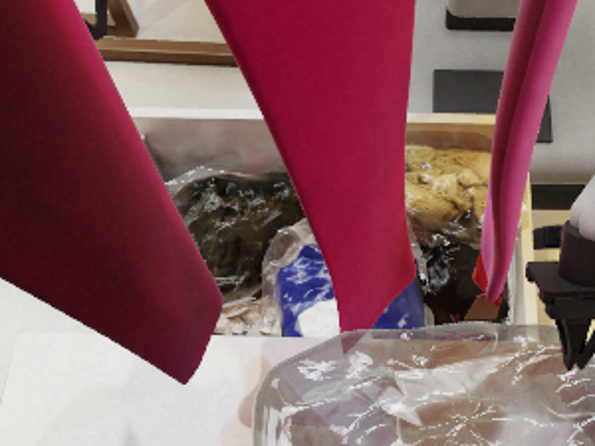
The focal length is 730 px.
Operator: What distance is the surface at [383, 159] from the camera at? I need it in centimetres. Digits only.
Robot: 55.7
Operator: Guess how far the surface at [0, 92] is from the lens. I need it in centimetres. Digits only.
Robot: 36.6
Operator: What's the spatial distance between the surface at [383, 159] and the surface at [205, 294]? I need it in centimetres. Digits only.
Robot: 22.9
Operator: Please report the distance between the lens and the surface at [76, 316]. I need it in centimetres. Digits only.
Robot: 47.4
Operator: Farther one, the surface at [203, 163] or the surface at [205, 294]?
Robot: surface at [203, 163]
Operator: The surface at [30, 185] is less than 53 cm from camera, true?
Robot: Yes.
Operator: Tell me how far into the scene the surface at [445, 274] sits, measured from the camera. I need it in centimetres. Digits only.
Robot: 100.2
